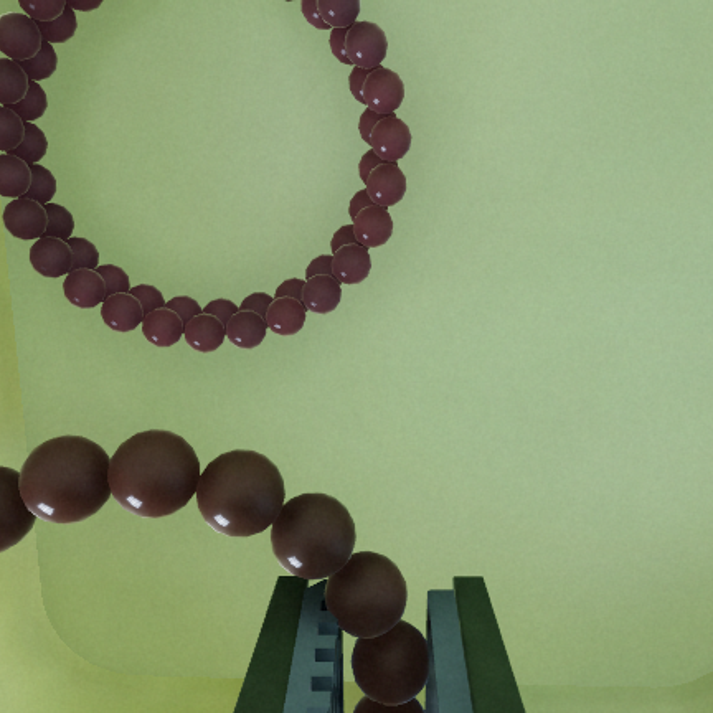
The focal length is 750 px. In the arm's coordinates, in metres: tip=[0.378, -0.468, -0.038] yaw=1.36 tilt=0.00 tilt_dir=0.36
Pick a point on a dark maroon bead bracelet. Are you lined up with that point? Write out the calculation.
Dark maroon bead bracelet: pixel (20, 172)
Spot straight below the gripper: (381, 503)
Gap right in the picture ≈ -0.050 m
Gap up in the picture ≈ 0.056 m
Picture right, in the arm's axes = (cos(yaw), sin(yaw)) = (cos(1.36), sin(1.36)) = (0.209, 0.978)
Picture up, in the arm's axes = (-sin(yaw), cos(yaw)) = (-0.978, 0.209)
Move = gap right × picture right + gap up × picture up = -0.050 × (0.209, 0.978) + 0.056 × (-0.978, 0.209) = (-0.065, -0.037) m
Target = tip + move = (0.378, -0.468) + (-0.065, -0.037) = (0.313, -0.505) m
Length of the move = √((-0.065)² + (-0.037)²) = 0.075 m
Lined up (within 0.02 m)? 0.075 ≥ 0.02, so no
